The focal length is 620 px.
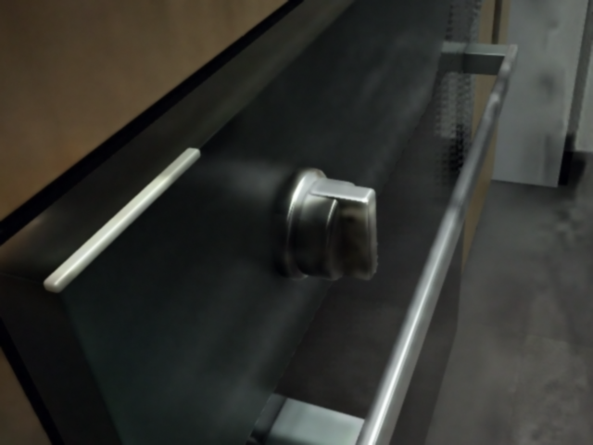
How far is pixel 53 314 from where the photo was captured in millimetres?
133

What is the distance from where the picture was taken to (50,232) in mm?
143

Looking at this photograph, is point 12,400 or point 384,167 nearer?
point 12,400

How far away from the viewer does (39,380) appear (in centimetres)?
15.4

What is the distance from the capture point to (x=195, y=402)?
19.0 centimetres

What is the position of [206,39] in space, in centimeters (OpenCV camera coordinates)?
(-3.1, -6.2, 21.2)

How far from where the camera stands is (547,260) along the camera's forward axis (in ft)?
4.000

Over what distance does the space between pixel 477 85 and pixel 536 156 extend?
0.582 metres

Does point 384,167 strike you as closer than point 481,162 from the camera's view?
Yes

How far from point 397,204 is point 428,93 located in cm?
8.5

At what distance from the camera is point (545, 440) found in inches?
35.46

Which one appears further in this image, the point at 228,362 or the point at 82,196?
the point at 228,362

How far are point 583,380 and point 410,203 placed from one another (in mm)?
690

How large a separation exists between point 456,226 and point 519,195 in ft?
3.678

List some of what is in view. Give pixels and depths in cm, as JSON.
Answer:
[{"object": "oven knob", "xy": [323, 230], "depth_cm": 21.9}]

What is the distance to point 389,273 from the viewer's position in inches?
17.02

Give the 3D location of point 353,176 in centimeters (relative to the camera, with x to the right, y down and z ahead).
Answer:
(2.8, -2.3, 30.5)

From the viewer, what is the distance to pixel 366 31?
288 mm
